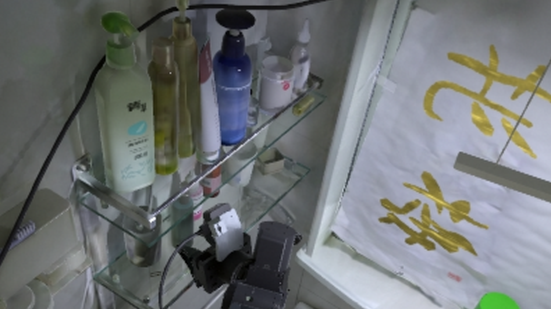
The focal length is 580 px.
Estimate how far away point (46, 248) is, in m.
0.757
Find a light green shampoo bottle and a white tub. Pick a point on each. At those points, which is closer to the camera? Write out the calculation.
Light green shampoo bottle: at (131, 142), depth ≈ 79.7 cm
White tub: at (273, 103), depth ≈ 101.0 cm
Compare the depths: 79.7 < 101.0
Answer: light green shampoo bottle
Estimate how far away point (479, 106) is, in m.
0.921
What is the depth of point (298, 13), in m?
1.024
